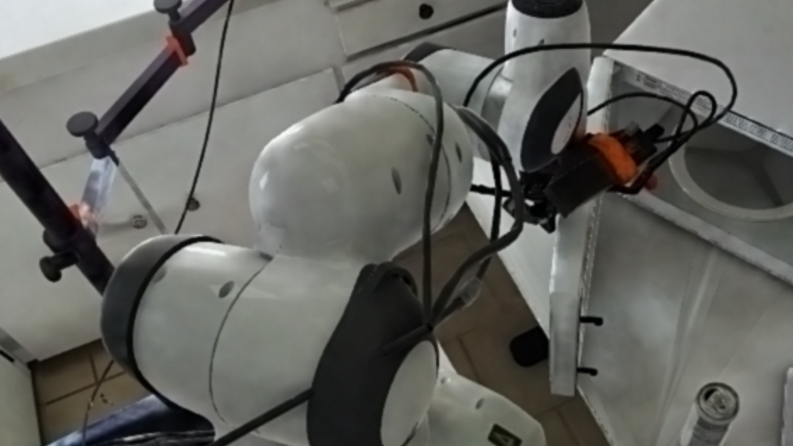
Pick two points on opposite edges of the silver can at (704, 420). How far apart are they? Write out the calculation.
Real span: about 5.6 cm
Edges: (689, 413), (729, 431)
Apparent span = sqrt((729 - 689)^2 + (431 - 413)^2) = 44 px
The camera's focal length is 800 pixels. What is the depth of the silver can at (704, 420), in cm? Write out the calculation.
Distance = focal length * real span / apparent span = 800 * 5.6 / 44 = 101.8 cm
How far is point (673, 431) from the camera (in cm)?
119.2
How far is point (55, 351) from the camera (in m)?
2.15
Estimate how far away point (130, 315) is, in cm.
47.2
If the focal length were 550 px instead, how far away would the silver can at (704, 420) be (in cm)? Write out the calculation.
Distance = focal length * real span / apparent span = 550 * 5.6 / 44 = 70.0 cm
